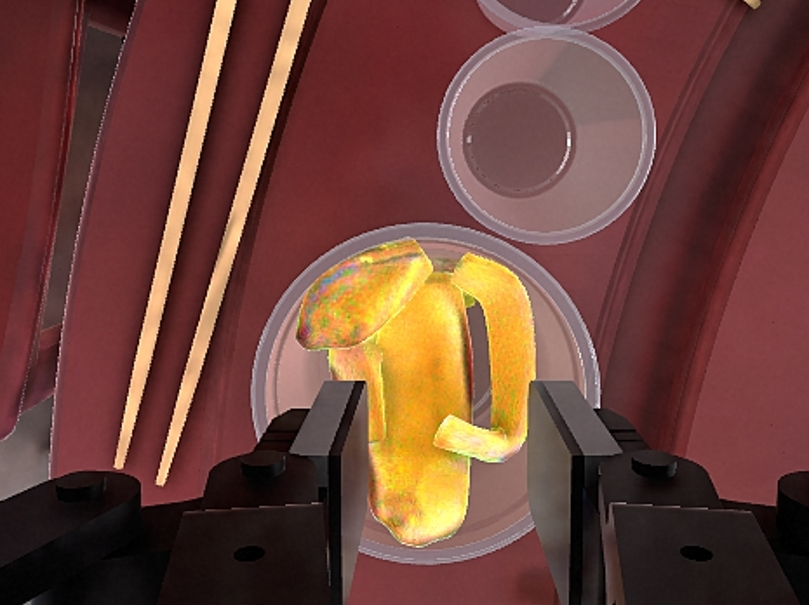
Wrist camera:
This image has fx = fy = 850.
Let's figure out how wide the clear cup at pixel column 555, row 169 is. [centimeters] Round it.

~7 cm

What's the z-distance of the chopstick at pixel column 138, row 386 from the camera, in centimeters? Round it.

~35 cm

From the camera, how far is the yellow banana peel at pixel column 394, row 341, in centimeters? Round it.

~33 cm

If I'm looking through this camera, how far away is the clear cup at pixel column 555, row 169, in centimeters? Round it.

~34 cm

